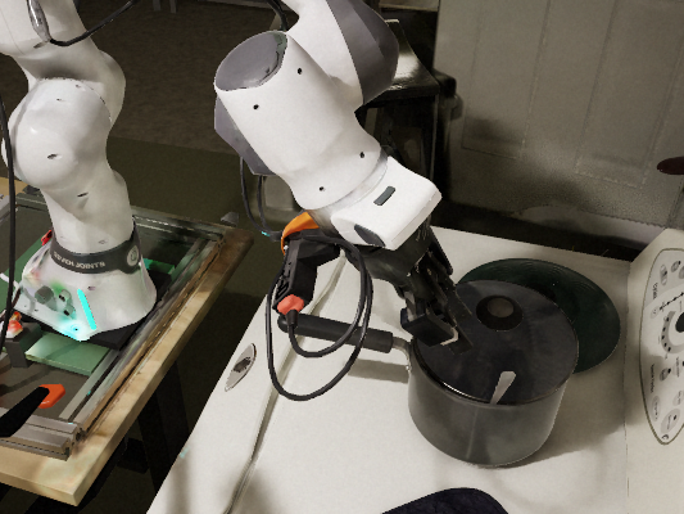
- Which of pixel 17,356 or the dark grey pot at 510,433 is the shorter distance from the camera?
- When pixel 17,356 and the dark grey pot at 510,433 are compared by distance to the camera, the closer is the dark grey pot at 510,433.
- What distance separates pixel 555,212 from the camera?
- From where the picture was taken, pixel 555,212 is about 98.8 inches away.
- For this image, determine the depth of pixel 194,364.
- From where the picture was taken, pixel 194,364 is about 88.4 inches away.
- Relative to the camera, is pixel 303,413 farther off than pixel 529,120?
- No.
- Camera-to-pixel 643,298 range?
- From where the picture was taken, pixel 643,298 is about 43.3 inches away.
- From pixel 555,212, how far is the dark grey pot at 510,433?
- distance from pixel 555,212 to the dark grey pot at 510,433 is roughly 69.0 inches
